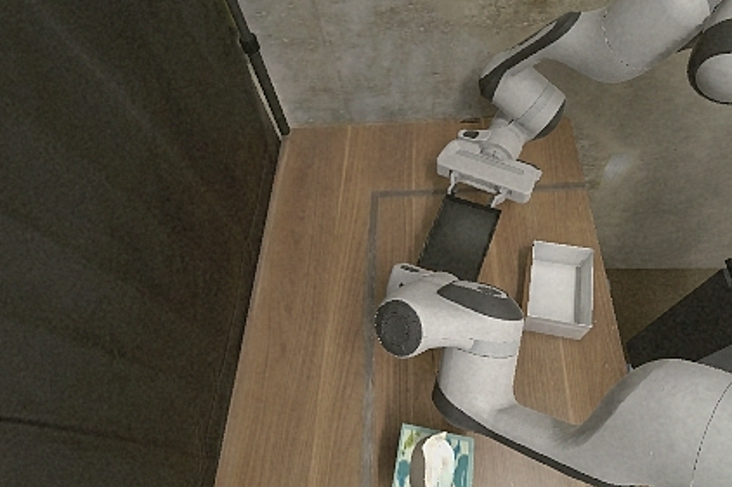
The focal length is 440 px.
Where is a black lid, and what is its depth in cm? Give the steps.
Pixel: (470, 226)
Edges: (431, 228), (489, 248)
Span in pixels = √((489 - 431)² + (248 - 228)²) = 61 px
True span ≈ 11.6 cm
Distance from the camera = focal length · true span / span in pixels = 440 · 11.6 / 61 = 83.7 cm
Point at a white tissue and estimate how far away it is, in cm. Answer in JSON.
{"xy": [437, 479], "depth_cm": 61.1}
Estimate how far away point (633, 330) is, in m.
1.699
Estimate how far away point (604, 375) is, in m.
0.797
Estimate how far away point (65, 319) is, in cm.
46.8
